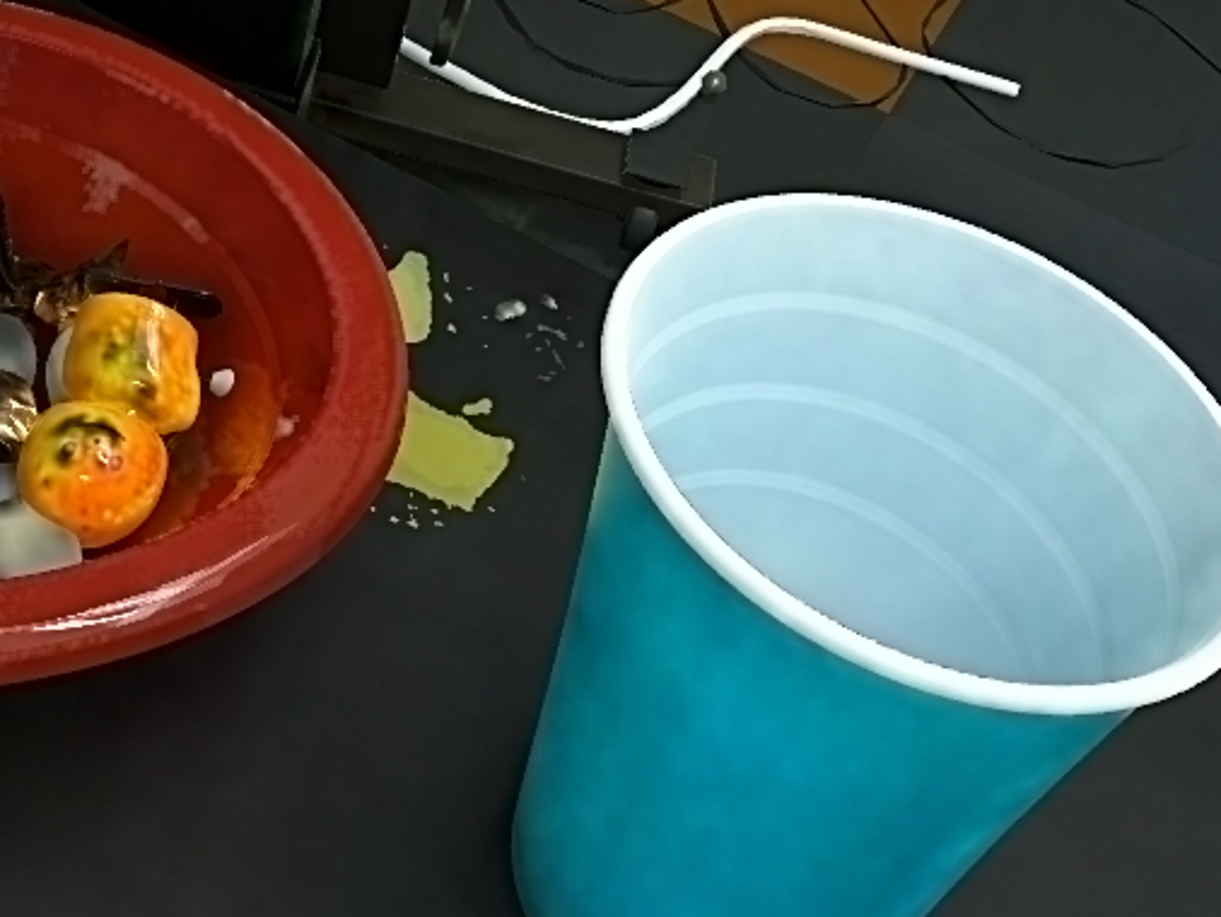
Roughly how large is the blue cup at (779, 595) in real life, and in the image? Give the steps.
Actual span: about 12.8 cm
Edges: (511, 837), (1108, 299)
Apparent span = sqrt((1108 - 511)^2 + (837 - 299)^2) = 804 px
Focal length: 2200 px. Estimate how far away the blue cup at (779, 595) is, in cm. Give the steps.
Distance = focal length * actual span / apparent span = 2200 * 12.8 / 804 = 35.0 cm
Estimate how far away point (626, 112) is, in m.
1.858
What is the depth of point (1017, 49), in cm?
206.6
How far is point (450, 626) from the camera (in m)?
0.413
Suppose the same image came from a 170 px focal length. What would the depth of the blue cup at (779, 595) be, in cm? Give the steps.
Distance = focal length * actual span / apparent span = 170 * 12.8 / 804 = 2.7 cm
